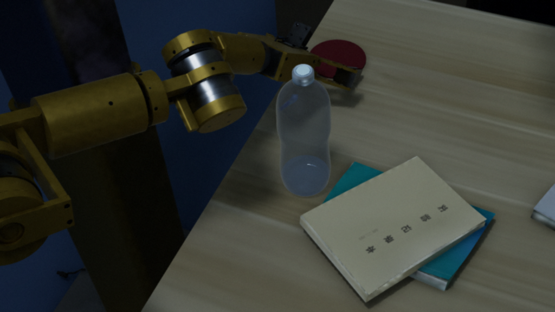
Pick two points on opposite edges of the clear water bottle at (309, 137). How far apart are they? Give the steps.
Real size ~ 6.3 cm
Edge pixels: (279, 137), (328, 137)
Apparent size = 328 - 279 = 49 px
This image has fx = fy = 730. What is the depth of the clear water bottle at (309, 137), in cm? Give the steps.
Depth = focal length * real size / apparent size = 730 * 6.3 / 49 = 93.9 cm
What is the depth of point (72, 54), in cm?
99.3
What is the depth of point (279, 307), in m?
0.89
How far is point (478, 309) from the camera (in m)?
0.87
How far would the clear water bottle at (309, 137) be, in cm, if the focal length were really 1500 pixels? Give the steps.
Depth = focal length * real size / apparent size = 1500 * 6.3 / 49 = 192.9 cm
